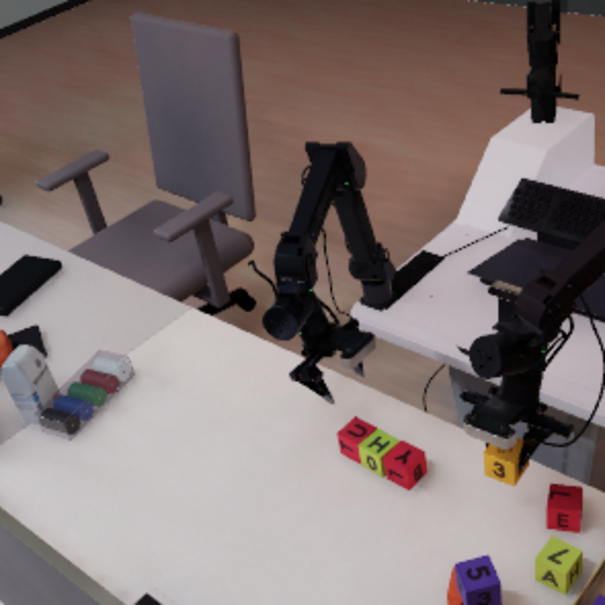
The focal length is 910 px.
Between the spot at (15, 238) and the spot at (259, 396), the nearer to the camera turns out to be the spot at (259, 396).
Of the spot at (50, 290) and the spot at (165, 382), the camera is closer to the spot at (165, 382).
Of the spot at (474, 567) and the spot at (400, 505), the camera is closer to the spot at (474, 567).
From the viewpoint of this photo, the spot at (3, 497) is 1.6 meters away.
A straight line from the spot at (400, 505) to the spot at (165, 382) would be 0.6 meters long.
